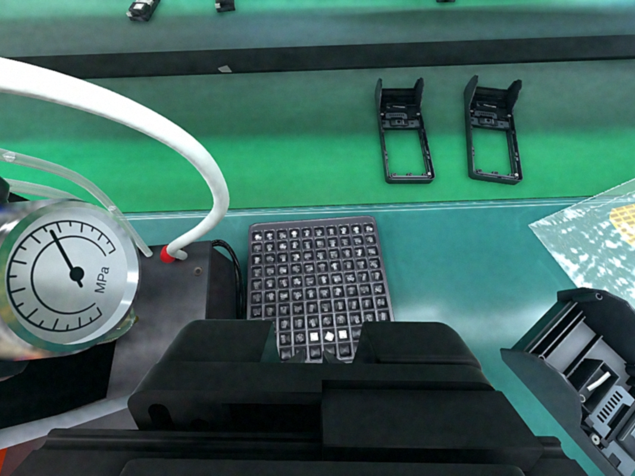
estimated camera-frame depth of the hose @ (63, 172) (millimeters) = 113
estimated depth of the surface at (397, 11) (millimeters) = 500
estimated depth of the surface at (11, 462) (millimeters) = 134
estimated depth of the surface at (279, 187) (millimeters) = 341
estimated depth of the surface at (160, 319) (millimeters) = 166
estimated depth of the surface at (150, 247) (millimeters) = 185
